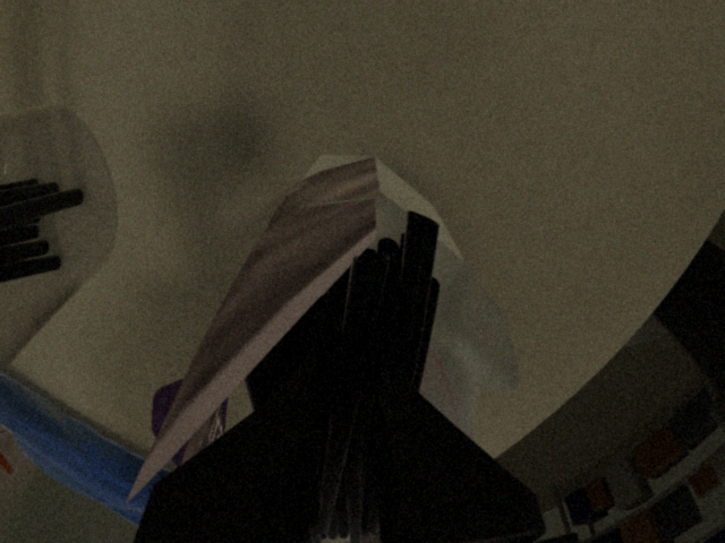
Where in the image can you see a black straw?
(351, 361)

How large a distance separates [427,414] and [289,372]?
6.4 centimetres

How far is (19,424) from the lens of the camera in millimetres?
202

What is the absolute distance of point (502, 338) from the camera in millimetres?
73

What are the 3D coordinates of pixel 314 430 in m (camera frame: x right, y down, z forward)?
(-0.015, 0.049, 0.097)

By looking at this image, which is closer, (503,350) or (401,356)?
(503,350)

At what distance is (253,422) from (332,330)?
4.6 cm

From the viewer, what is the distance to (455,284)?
10.2 centimetres

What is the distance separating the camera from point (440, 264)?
4.84 inches

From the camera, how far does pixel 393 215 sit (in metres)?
0.137

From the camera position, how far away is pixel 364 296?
0.270 ft

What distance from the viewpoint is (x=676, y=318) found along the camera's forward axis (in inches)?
10.99

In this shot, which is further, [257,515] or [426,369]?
[426,369]

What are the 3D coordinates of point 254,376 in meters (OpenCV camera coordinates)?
(-0.034, 0.033, 0.102)

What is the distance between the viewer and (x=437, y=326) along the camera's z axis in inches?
5.14

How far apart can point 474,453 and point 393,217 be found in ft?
0.329

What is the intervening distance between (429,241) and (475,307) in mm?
20

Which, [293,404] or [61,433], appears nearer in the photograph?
[293,404]
